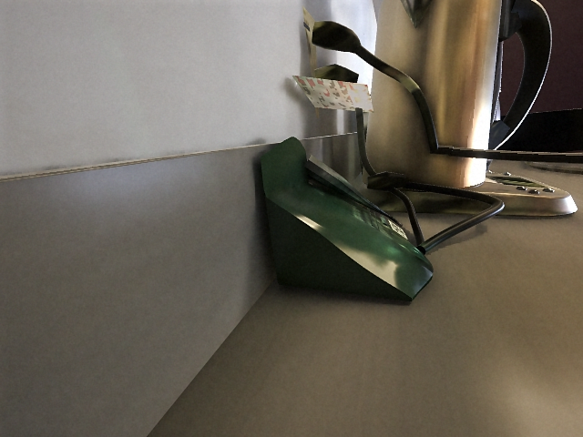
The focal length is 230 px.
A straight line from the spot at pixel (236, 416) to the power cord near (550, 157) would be 34.2 cm long.
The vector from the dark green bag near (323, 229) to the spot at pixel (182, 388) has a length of 10.6 cm.
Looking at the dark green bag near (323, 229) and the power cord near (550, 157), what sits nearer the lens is the dark green bag.
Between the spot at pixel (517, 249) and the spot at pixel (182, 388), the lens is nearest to the spot at pixel (182, 388).
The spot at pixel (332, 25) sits 23.6 cm from the camera.
